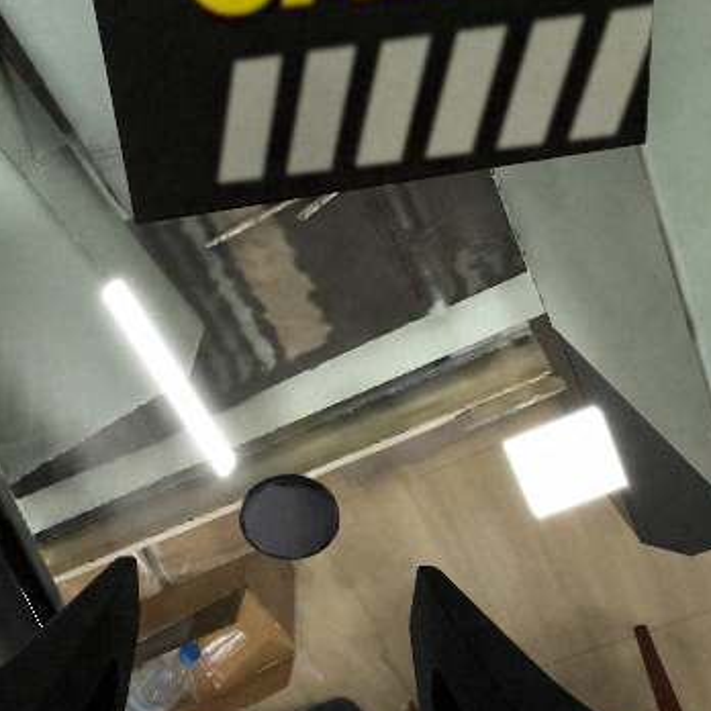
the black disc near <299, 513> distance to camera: 125 millimeters
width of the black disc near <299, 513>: 19 millimeters
